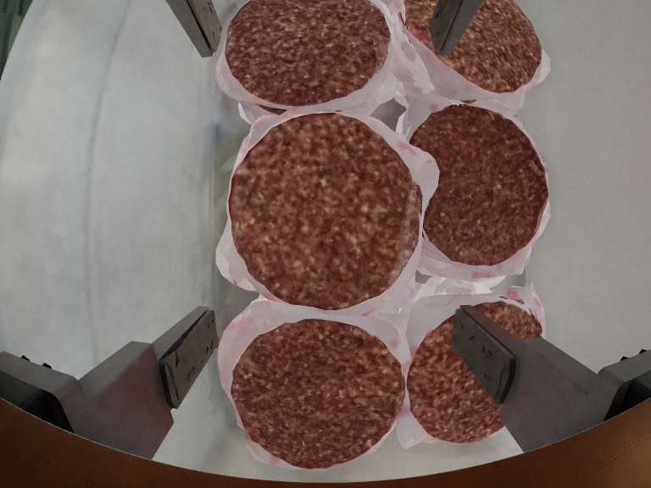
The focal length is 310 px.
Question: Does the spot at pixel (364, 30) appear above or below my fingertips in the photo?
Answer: above

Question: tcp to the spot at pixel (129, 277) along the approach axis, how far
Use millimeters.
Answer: 33 mm

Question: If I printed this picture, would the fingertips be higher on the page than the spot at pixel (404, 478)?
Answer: yes

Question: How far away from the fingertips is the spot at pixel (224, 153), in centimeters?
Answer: 19.7 cm

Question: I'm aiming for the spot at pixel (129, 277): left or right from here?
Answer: left

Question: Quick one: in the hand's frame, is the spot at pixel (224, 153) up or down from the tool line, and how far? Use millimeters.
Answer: 82 mm up

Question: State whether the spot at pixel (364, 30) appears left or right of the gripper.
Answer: right

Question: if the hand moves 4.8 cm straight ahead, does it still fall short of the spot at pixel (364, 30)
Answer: yes

